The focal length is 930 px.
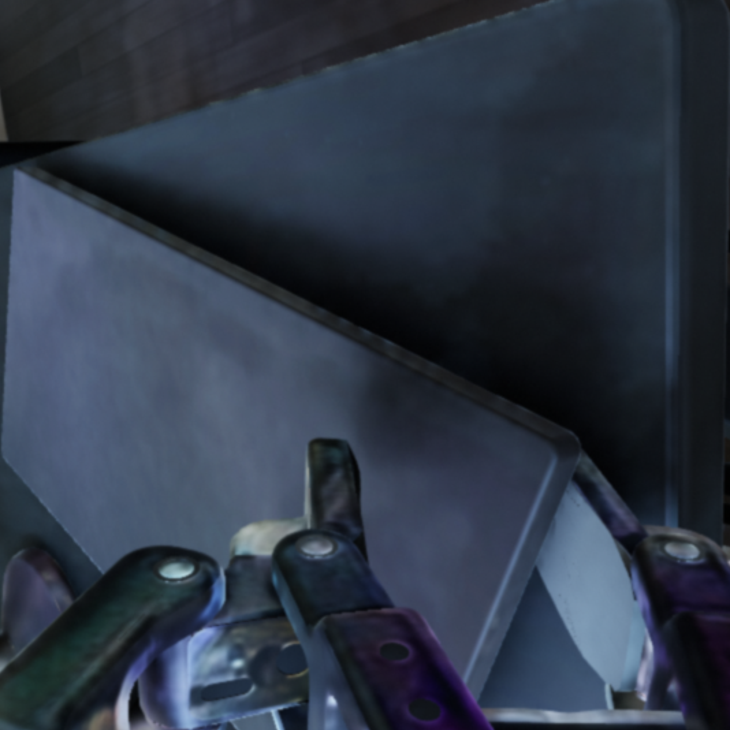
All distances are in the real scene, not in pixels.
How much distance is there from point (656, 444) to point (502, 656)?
0.206 ft

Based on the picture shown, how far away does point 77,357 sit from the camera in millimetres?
307

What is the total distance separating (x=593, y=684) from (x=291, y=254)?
11.9 centimetres

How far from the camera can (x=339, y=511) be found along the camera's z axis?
0.445ft

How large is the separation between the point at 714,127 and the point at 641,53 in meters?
0.017

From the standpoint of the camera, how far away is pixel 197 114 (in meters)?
0.251

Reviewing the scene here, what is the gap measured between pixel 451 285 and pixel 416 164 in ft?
0.082

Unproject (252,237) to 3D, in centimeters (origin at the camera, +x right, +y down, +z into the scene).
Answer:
(-2.9, -3.2, 24.1)

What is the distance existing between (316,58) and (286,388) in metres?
1.119

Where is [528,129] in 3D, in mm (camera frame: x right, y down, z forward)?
(28, -40, 170)

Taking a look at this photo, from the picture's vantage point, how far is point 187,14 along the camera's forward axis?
147.3cm

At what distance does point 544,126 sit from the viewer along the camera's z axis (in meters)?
0.168

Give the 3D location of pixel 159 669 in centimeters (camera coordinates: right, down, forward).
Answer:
(-2.6, 3.8, 11.2)

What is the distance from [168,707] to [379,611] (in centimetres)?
3.4

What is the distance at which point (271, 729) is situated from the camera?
0.238 meters

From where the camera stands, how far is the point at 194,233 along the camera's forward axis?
0.262m

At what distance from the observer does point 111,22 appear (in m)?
1.670

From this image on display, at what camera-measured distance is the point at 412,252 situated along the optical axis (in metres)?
0.197
